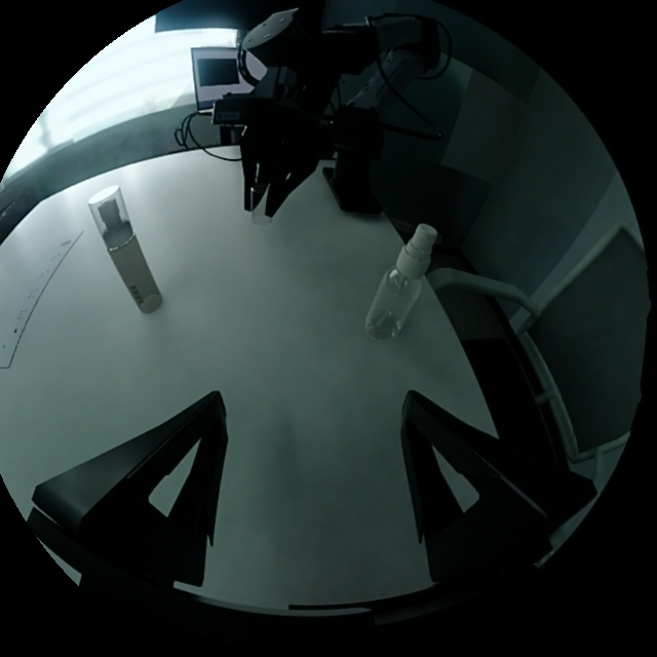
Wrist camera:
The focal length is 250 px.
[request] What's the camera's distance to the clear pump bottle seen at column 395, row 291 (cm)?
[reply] The clear pump bottle seen at column 395, row 291 appears at a camera distance of 17.2 cm.
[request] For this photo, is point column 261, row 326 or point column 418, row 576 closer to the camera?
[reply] Between point column 418, row 576 and point column 261, row 326, the nearer to the camera turns out to be point column 418, row 576.
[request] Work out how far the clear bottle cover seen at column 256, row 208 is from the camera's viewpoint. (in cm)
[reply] Seen from the camera, the clear bottle cover seen at column 256, row 208 lies at a depth of 23.2 cm.
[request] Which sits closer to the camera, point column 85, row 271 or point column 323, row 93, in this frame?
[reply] Point column 85, row 271 and point column 323, row 93 differ in depth, and the closer of them is point column 323, row 93.
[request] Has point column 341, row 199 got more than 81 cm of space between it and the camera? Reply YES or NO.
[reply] NO
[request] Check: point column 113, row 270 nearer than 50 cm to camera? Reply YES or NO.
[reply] YES
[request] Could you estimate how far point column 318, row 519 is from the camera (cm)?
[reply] From the lens, point column 318, row 519 is about 13.1 cm away.
